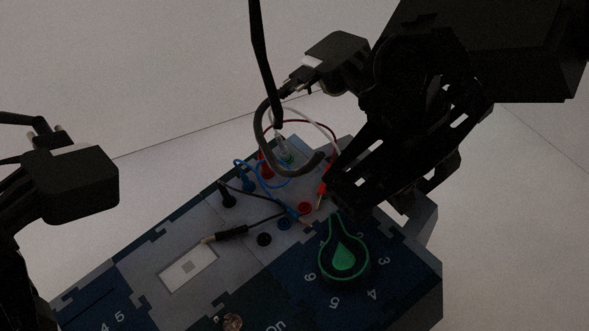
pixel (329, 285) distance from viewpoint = 51.1cm
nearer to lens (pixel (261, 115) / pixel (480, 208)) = pixel (261, 115)
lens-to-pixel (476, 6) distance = 33.5cm
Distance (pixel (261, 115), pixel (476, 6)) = 18.6cm
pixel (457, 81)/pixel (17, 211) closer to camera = pixel (17, 211)
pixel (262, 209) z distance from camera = 57.2cm
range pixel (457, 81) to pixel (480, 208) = 30.0cm
